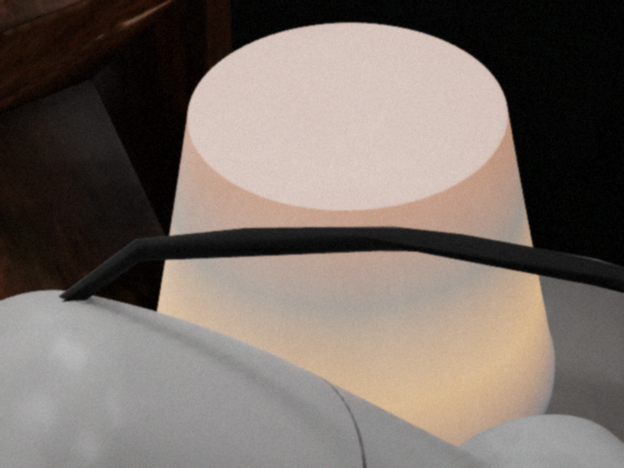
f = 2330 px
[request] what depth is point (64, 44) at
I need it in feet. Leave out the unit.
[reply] 3.9
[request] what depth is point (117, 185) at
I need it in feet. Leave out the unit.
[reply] 4.4
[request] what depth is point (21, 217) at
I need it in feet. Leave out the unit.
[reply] 4.3
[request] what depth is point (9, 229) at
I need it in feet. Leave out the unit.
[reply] 4.3
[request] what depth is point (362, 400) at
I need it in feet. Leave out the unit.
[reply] 2.3
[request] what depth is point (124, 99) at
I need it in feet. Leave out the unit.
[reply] 4.4
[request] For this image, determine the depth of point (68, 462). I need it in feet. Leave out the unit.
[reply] 1.9
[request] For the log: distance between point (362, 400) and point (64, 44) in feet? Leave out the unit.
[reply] 1.8
